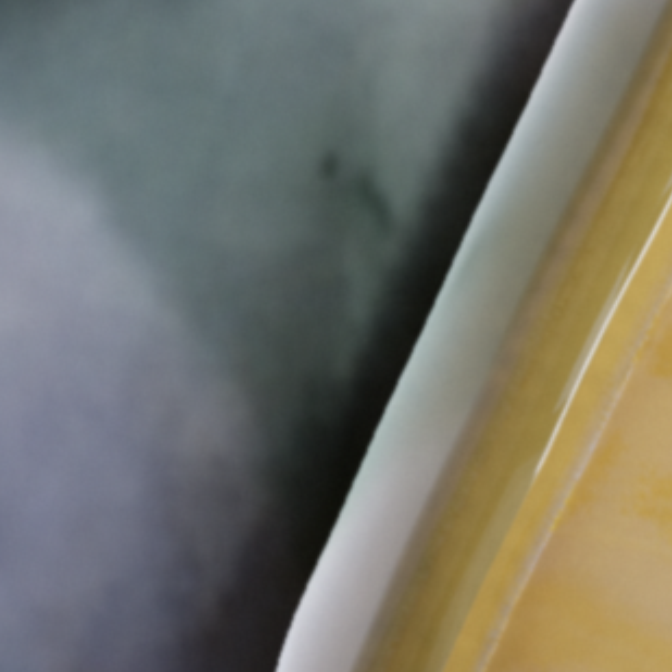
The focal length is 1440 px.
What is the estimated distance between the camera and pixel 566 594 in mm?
100

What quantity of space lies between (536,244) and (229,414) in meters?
0.03

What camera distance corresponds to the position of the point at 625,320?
0.07 metres

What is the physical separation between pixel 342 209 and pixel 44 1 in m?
0.02

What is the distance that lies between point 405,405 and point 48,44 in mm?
26

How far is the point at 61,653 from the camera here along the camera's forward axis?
9.1cm

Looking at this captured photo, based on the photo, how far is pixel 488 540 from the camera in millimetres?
68

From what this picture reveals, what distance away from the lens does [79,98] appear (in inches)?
2.97

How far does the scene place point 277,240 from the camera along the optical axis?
86mm

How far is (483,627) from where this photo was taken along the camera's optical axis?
0.07 meters

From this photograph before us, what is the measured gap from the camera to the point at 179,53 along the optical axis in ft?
0.25

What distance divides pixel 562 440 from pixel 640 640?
0.05 meters

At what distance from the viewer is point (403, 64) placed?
0.09 metres

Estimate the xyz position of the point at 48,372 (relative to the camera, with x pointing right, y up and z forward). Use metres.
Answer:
(-0.016, -0.002, 0.082)

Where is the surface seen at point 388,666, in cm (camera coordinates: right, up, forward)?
(0.3, -1.6, 7.0)

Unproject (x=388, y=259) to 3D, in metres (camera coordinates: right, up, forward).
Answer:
(0.003, 0.005, 0.092)
